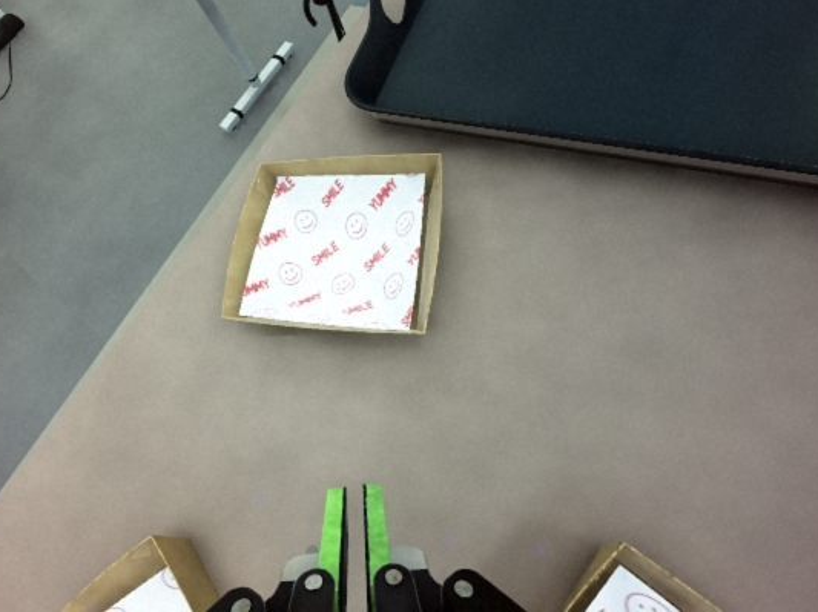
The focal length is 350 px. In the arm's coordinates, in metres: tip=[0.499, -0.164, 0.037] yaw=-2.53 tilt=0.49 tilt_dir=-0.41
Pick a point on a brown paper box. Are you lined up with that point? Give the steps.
Brown paper box: at (250, 223)
Spot straight below the gripper: (390, 479)
Gap right in the picture ~ -0.093 m
Gap up in the picture ~ 0.185 m
Picture right, in the arm's axes = (cos(yaw), sin(yaw)) = (cos(-2.53), sin(-2.53)) = (-0.819, -0.574)
Picture up, in the arm's axes = (-sin(yaw), cos(yaw)) = (0.574, -0.819)
Move = gap right * picture right + gap up * picture up = -0.093 * (-0.819, -0.574) + 0.185 * (0.574, -0.819) = (0.182, -0.098) m
Target = tip + move = (0.499, -0.164) + (0.182, -0.098) = (0.681, -0.262) m
Length of the move = sqrt(0.182**2 + (-0.098)**2) = 0.207 m
Lined up (within 0.02 m)? 0.207 >= 0.02, so no
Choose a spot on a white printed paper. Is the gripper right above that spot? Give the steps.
White printed paper: at (313, 273)
Spot straight below the gripper: (390, 479)
Gap right in the picture ~ -0.051 m
Gap up in the picture ~ 0.146 m
Picture right, in the arm's axes = (cos(yaw), sin(yaw)) = (cos(-2.53), sin(-2.53)) = (-0.819, -0.574)
Picture up, in the arm's axes = (-sin(yaw), cos(yaw)) = (0.574, -0.819)
Move = gap right * picture right + gap up * picture up = -0.051 * (-0.819, -0.574) + 0.146 * (0.574, -0.819) = (0.126, -0.090) m
Target = tip + move = (0.499, -0.164) + (0.126, -0.090) = (0.625, -0.254) m
Length of the move = sqrt(0.126**2 + (-0.090)**2) = 0.155 m
Lined up (within 0.02 m)? 0.155 >= 0.02, so no
